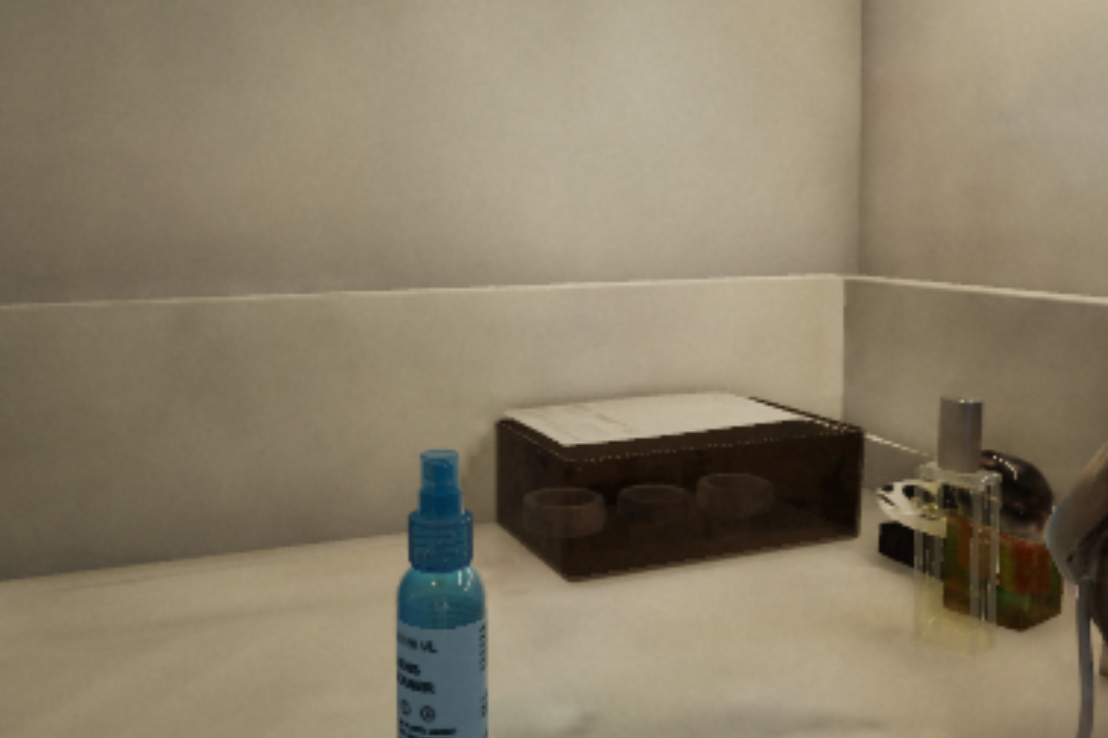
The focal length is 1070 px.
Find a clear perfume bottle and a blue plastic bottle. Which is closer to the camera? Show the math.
Clear perfume bottle: at (959, 621), depth ≈ 49.5 cm
Blue plastic bottle: at (451, 613), depth ≈ 35.0 cm
Compare the depths: 35.0 < 49.5
Closer: blue plastic bottle
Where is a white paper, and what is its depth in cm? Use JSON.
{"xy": [674, 410], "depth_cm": 68.9}
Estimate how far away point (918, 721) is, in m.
0.433
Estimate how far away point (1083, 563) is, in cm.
36.3
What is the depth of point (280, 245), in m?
0.660
